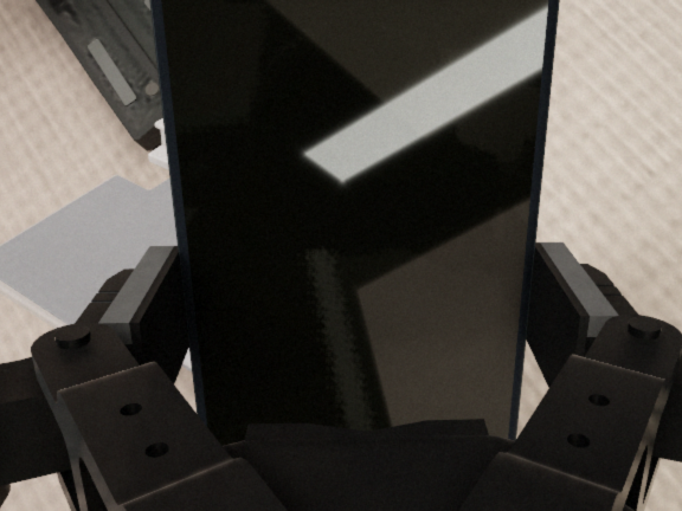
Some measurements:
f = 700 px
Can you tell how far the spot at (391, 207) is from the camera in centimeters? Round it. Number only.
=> 14
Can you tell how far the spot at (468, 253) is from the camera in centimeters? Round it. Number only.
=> 14
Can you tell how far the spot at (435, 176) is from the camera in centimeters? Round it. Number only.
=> 14
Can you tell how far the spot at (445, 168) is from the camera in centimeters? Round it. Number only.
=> 14
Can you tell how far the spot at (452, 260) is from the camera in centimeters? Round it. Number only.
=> 14
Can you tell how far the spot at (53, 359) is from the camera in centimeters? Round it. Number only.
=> 10
